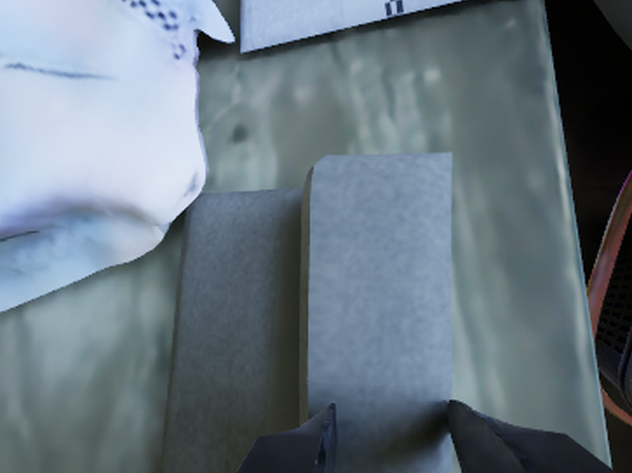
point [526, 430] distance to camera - 0.052 m
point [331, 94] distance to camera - 0.157 m
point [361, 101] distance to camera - 0.150 m
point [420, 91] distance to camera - 0.140 m
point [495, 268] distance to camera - 0.120 m
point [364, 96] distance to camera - 0.150 m
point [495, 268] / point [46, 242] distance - 0.220 m
